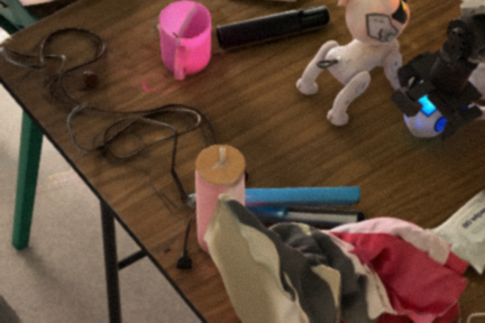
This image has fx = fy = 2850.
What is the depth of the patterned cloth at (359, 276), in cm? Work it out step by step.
Real span: about 37.5 cm
Opposite edges: (211, 255), (464, 291)
Span in the image = sqrt((464 - 211)^2 + (291 - 255)^2) = 256 px
Distance from the camera = focal length * real span / span in the image = 2850 * 37.5 / 256 = 417.5 cm
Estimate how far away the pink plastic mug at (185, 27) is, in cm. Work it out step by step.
Real span: about 12.2 cm
Opposite edges: (185, 0), (185, 75)
Span in the image = 75 - 0 = 75 px
Distance from the camera = focal length * real span / span in the image = 2850 * 12.2 / 75 = 463.6 cm
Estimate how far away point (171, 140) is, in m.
4.493
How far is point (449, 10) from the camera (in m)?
4.685
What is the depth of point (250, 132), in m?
4.506
